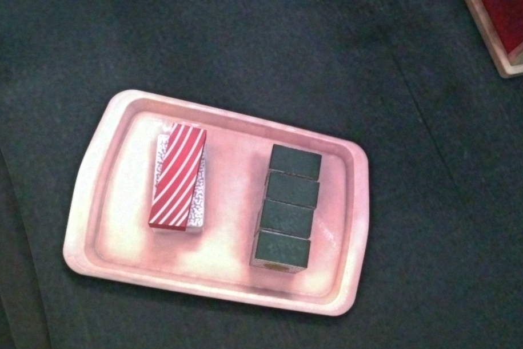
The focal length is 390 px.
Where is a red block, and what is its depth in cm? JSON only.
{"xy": [174, 174], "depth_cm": 27.2}
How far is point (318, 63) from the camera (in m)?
0.36
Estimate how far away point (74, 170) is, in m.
0.30
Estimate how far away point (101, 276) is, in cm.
26.9
